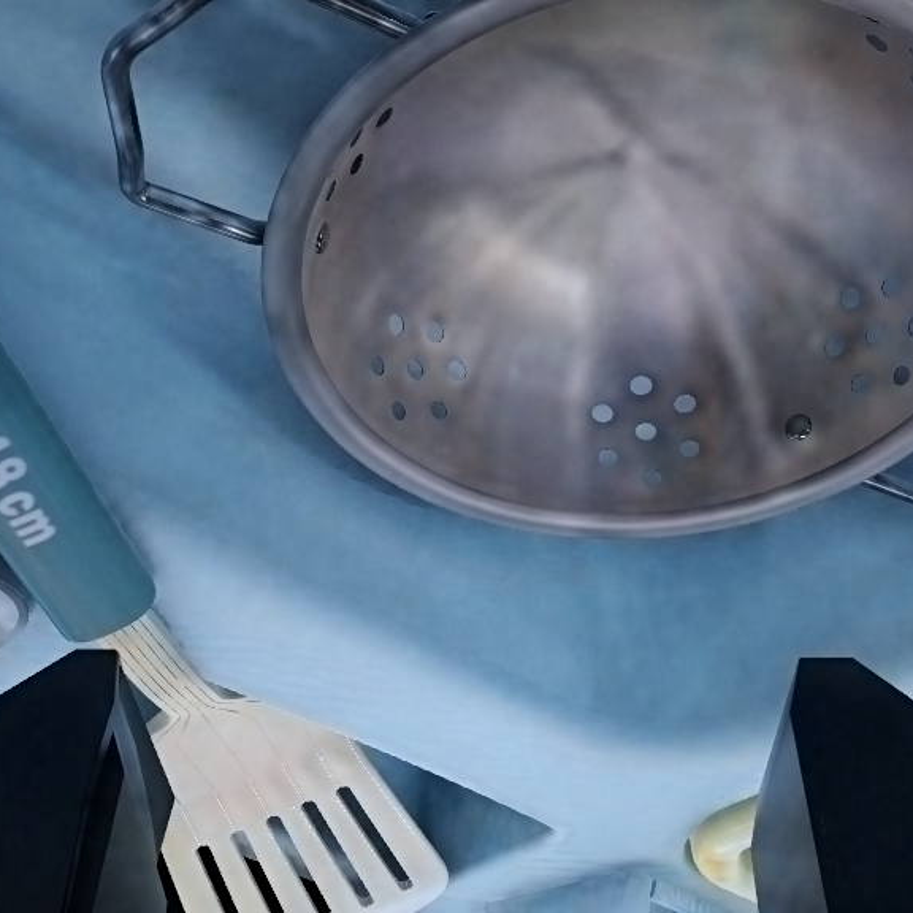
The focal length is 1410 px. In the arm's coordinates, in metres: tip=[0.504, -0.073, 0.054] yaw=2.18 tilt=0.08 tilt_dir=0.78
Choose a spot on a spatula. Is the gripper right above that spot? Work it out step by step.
Spatula: at (208, 763)
Where the gripper would land: (455, 78)
Error right in the picture ≈ -0.043 m
Error up in the picture ≈ -0.102 m
Picture right, in the arm's axes = (cos(yaw), sin(yaw)) = (cos(2.18), sin(2.18)) = (-0.572, 0.820)
Picture up, in the arm's axes = (-sin(yaw), cos(yaw)) = (-0.820, -0.572)
Move = error right × picture right + error up × picture up = -0.043 × (-0.572, 0.820) + (-0.102) × (-0.820, -0.572) = (0.108, 0.023) m
Target = tip + move = (0.504, -0.073) + (0.108, 0.023) = (0.612, -0.050) m
Distance to move = √(0.108² + 0.023²) = 0.110 m
Lined up (within 0.02 m)? 0.110 ≥ 0.02, so no
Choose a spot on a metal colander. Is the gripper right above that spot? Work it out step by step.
Metal colander: at (606, 259)
Where the gripper would land: (455, 78)
Error right in the picture ≈ 0.022 m
Error up in the picture ≈ -0.036 m
Picture right, in the arm's axes = (cos(yaw), sin(yaw)) = (cos(2.18), sin(2.18)) = (-0.572, 0.820)
Picture up, in the arm's axes = (-sin(yaw), cos(yaw)) = (-0.820, -0.572)
Move = error right × picture right + error up × picture up = 0.022 × (-0.572, 0.820) + (-0.036) × (-0.820, -0.572) = (0.017, 0.039) m
Target = tip + move = (0.504, -0.073) + (0.017, 0.039) = (0.521, -0.034) m
Distance to move = √(0.017² + 0.039²) = 0.043 m
Lined up (within 0.02 m)? 0.043 ≥ 0.02, so no
